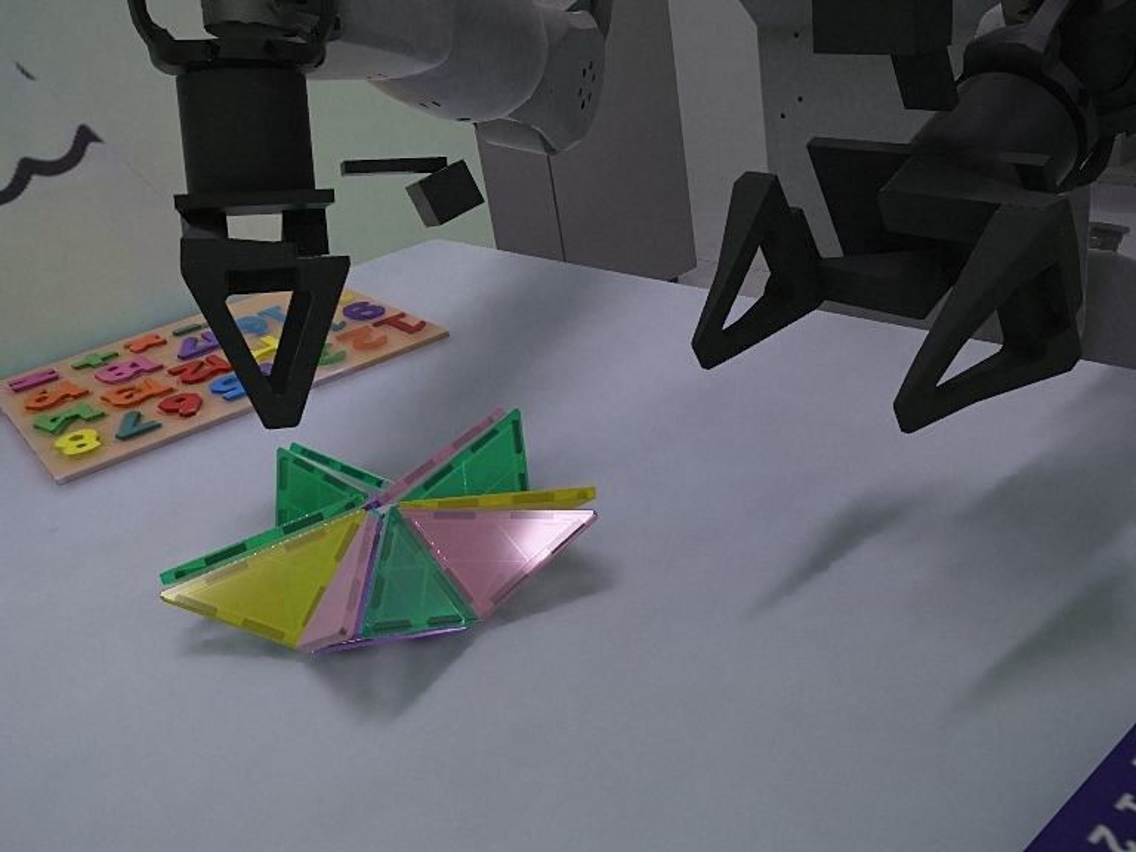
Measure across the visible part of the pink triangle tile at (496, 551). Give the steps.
True size ≈ 4.6 cm
Edges: (496, 609), (497, 508)
Apparent size = sqrt((497 - 496)^2 + (609 - 508)^2) = 101 px
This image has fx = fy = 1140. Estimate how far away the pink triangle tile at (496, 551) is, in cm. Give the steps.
Depth = focal length * true size / apparent size = 1140 * 4.6 / 101 = 51.9 cm
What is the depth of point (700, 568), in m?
0.53
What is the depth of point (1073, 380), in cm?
63.8
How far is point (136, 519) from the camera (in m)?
0.66
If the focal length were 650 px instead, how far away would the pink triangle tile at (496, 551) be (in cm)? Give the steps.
Depth = focal length * true size / apparent size = 650 * 4.6 / 101 = 29.6 cm
